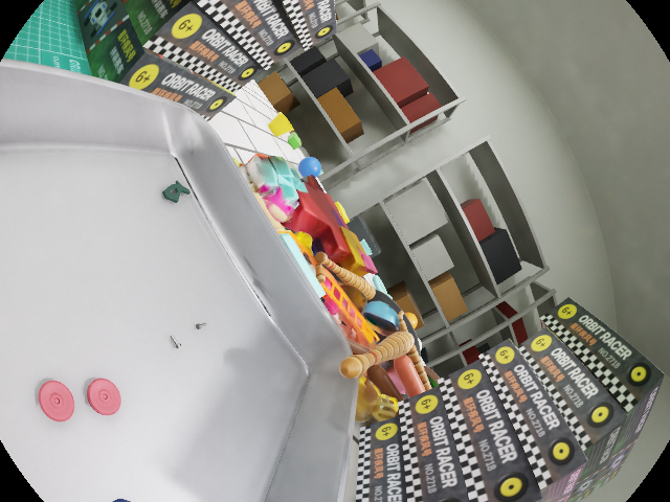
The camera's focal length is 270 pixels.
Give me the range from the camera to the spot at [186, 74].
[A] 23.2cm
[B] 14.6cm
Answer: B
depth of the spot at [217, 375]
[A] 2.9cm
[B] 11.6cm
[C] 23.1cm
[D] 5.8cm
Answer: B
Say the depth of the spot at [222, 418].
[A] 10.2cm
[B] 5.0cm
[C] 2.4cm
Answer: A
